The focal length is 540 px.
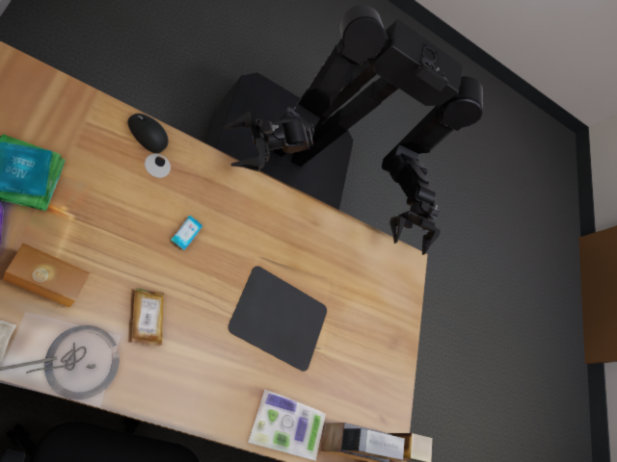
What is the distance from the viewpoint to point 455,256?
305.7 centimetres

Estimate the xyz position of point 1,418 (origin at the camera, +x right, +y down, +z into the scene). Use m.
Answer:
(-0.974, 0.595, 1.707)

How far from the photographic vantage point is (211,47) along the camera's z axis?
2.60m

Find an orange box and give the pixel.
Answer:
[61, 278]

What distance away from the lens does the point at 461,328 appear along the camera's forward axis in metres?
2.91

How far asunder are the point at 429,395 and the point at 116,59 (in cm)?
212.8

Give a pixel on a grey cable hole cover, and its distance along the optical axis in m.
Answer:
[152,171], 1.416 m

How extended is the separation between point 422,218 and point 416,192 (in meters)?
0.08

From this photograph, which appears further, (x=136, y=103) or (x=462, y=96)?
(x=136, y=103)

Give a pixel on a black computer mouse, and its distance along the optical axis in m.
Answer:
(158, 140), 1.412 m

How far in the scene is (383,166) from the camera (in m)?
2.00

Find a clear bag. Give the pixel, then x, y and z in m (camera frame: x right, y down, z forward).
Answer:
[89,372], at (-0.484, 0.312, 1.188)

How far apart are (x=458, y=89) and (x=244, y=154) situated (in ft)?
3.06

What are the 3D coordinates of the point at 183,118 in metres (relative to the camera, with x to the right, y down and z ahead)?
(-0.555, -0.499, 2.392)

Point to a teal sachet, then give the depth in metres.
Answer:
(28, 164), 1.223 metres

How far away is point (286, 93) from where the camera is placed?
7.923ft

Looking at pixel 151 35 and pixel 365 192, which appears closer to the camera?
pixel 151 35

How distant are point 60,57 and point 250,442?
5.644 feet

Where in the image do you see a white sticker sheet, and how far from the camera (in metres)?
(272,420), 1.378 metres

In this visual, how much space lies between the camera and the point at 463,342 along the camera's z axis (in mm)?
2883

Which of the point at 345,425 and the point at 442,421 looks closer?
the point at 345,425

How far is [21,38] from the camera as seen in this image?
83.28 inches

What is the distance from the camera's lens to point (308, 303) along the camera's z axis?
1.54 m
